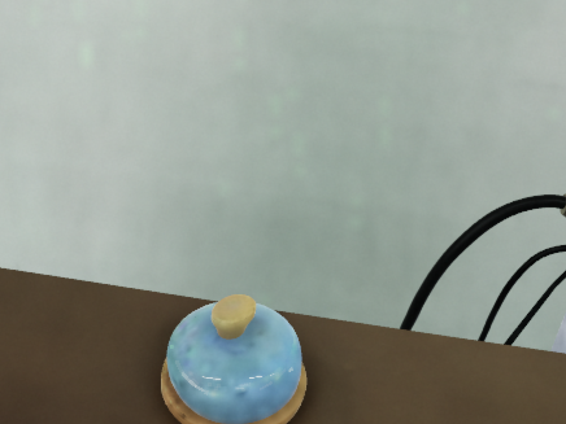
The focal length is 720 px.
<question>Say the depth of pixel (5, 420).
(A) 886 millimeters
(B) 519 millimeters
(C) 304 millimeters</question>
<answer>(C) 304 millimeters</answer>
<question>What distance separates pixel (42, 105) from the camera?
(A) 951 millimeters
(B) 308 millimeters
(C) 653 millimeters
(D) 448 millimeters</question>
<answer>(A) 951 millimeters</answer>
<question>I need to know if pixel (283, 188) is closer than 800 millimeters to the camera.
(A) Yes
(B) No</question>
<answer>(B) No</answer>
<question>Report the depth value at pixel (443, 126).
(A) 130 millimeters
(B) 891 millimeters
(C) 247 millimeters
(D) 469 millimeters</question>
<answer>(B) 891 millimeters</answer>
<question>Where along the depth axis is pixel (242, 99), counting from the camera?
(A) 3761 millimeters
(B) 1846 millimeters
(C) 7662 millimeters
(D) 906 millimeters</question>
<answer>(D) 906 millimeters</answer>
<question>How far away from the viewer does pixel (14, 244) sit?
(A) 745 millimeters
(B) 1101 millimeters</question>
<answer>(B) 1101 millimeters</answer>
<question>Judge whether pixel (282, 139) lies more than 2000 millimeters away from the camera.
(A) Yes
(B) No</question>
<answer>(B) No</answer>
